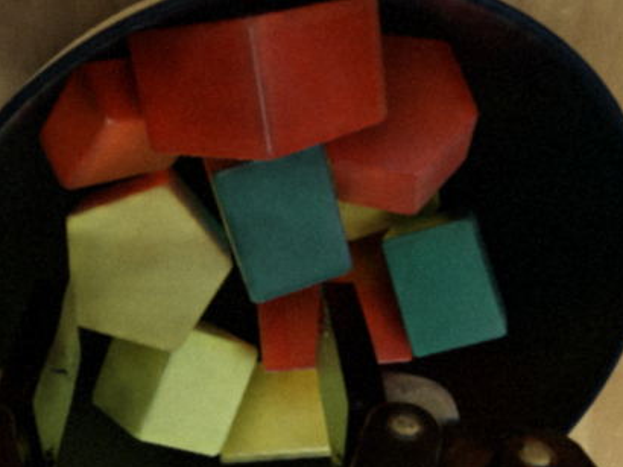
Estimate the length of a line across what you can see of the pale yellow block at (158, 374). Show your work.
Actual size ≈ 4.2 cm
Endpoints: (106, 354), (238, 406)
Size in the image = √((238 - 106)² + (406 - 354)²) = 142 px
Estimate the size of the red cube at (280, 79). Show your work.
Actual size ≈ 5.1 cm
Endpoints: (141, 106), (382, 60)
Size in the image = √((382 - 141)² + (106 - 60)²) = 245 px
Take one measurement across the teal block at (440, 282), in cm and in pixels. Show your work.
Actual size ≈ 2.7 cm
Endpoints: (396, 295), (492, 267)
Size in the image = √((492 - 396)² + (295 - 267)²) = 100 px
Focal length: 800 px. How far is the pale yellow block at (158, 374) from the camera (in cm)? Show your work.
Depth = focal length × actual size / size in the image = 800 × 4.2 / 142 = 23.7 cm
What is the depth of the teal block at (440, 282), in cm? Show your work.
Depth = focal length × actual size / size in the image = 800 × 2.7 / 100 = 21.6 cm
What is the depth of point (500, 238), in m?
0.229
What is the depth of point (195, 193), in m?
0.227
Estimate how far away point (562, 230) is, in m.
0.209
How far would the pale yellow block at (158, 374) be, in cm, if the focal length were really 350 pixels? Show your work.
Depth = focal length × actual size / size in the image = 350 × 4.2 / 142 = 10.4 cm
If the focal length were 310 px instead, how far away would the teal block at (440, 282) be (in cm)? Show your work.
Depth = focal length × actual size / size in the image = 310 × 2.7 / 100 = 8.4 cm
